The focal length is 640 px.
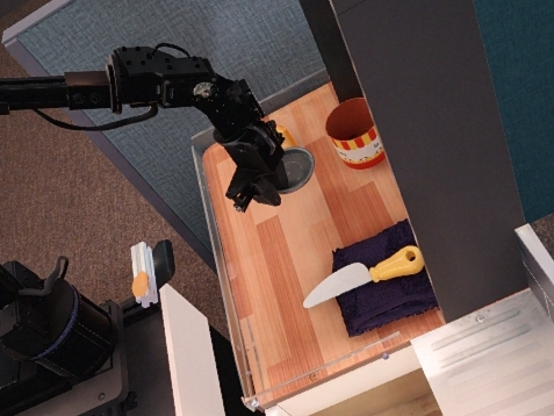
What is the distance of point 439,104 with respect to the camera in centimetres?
39.4

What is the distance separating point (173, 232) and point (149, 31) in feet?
2.842

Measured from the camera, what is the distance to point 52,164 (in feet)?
6.644

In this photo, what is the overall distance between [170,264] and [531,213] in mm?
702

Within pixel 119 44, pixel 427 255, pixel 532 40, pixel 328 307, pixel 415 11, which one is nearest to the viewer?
pixel 415 11

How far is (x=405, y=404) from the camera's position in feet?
2.173

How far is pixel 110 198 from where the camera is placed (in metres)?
1.798

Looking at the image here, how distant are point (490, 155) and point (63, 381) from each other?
20.84 inches

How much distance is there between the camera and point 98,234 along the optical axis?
173.1cm

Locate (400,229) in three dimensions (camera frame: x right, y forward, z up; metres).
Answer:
(0.126, 0.653, -0.022)

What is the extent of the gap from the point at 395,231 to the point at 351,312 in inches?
3.81

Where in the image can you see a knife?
[323, 292]

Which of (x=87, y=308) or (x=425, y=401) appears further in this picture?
(x=87, y=308)

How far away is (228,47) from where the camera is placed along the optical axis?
830 millimetres

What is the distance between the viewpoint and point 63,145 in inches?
81.15

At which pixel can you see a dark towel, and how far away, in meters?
(368, 307), 0.618 meters

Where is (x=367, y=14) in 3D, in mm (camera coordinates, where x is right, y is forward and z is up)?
(47, 339, 101)

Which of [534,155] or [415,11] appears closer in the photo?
[415,11]

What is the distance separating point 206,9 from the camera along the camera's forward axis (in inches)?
31.13
